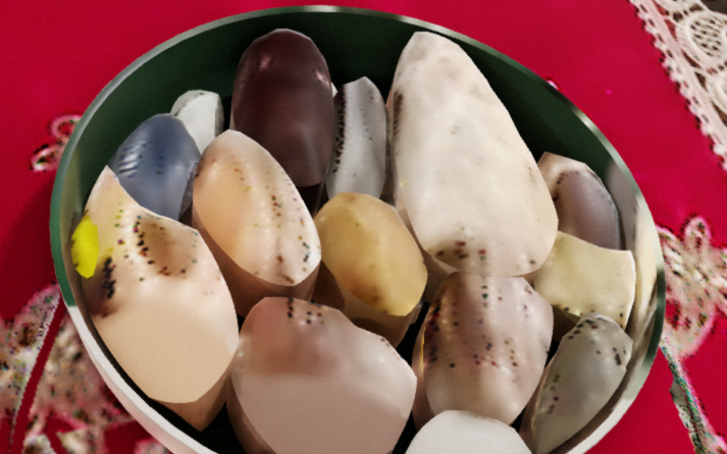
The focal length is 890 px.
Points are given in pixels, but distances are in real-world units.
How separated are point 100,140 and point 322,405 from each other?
8.8 centimetres

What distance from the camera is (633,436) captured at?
212 mm

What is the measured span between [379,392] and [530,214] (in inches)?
2.44

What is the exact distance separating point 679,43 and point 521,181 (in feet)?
0.422

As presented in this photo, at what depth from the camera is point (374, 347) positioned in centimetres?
18.7

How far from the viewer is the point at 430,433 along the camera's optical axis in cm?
17.8

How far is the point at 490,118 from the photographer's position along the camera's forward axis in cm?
22.8

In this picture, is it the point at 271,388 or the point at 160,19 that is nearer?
the point at 271,388

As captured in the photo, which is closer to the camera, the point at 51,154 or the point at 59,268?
the point at 59,268

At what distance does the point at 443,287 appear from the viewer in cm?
20.3

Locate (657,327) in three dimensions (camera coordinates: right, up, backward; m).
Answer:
(0.066, -0.023, -0.200)

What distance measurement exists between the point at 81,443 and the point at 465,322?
86mm

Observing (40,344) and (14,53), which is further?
(14,53)

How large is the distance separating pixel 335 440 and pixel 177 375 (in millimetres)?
34

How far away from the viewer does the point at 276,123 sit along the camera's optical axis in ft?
0.715

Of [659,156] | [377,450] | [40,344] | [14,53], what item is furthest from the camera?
[659,156]

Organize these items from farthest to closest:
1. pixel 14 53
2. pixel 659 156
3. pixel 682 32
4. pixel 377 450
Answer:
1. pixel 682 32
2. pixel 659 156
3. pixel 14 53
4. pixel 377 450

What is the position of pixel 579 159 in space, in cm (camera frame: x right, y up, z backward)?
(5.9, 1.9, -24.2)

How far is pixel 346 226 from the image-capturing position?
203 mm

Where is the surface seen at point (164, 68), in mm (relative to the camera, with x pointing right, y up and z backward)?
(-52, 41, -230)

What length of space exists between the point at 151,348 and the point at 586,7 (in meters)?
0.211

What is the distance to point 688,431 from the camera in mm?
216

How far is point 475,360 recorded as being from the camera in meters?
0.191
